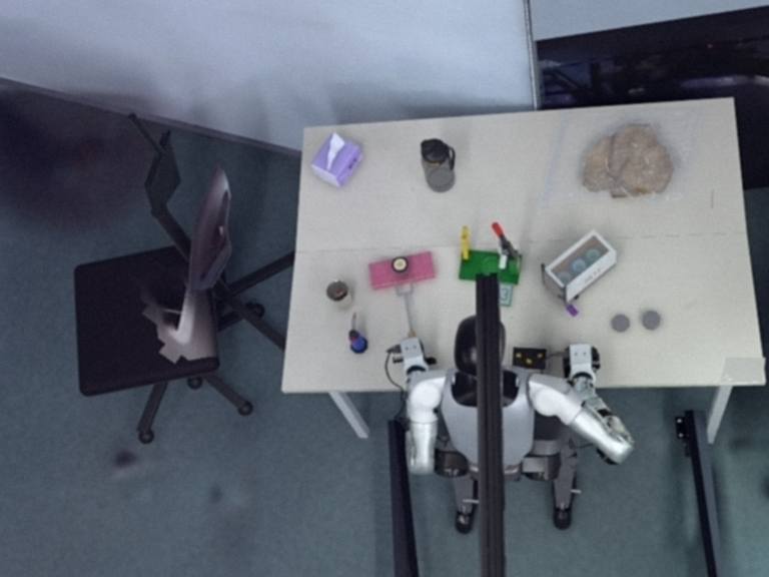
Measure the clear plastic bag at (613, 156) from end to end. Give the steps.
Actual span ≈ 37.6 cm
Edges: (550, 156), (693, 156)
Span in the image = 693 - 550 = 143 px
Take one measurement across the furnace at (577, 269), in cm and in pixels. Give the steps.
Actual span ≈ 18.6 cm
Edges: (554, 293), (606, 241)
Span in the image = sqrt((606 - 554)^2 + (293 - 241)^2) = 74 px
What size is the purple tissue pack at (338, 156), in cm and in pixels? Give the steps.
Actual span ≈ 12.9 cm
Edges: (323, 180), (349, 141)
Span in the image = sqrt((349 - 323)^2 + (180 - 141)^2) = 47 px
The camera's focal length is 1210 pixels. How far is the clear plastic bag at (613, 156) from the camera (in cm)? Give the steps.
Distance = focal length * actual span / span in the image = 1210 * 37.6 / 143 = 318.2 cm
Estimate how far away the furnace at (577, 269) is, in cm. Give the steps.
Distance = focal length * actual span / span in the image = 1210 * 18.6 / 74 = 304.1 cm
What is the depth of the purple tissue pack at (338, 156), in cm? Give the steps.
Distance = focal length * actual span / span in the image = 1210 * 12.9 / 47 = 332.1 cm
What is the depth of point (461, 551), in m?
3.69
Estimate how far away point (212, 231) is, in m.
3.40
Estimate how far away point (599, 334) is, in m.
3.07
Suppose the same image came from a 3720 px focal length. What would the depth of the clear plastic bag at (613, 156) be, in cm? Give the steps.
Distance = focal length * actual span / span in the image = 3720 * 37.6 / 143 = 978.1 cm
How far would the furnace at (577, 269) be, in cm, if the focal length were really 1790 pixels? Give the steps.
Distance = focal length * actual span / span in the image = 1790 * 18.6 / 74 = 449.9 cm
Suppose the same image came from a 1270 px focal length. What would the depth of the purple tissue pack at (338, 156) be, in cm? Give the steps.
Distance = focal length * actual span / span in the image = 1270 * 12.9 / 47 = 348.6 cm
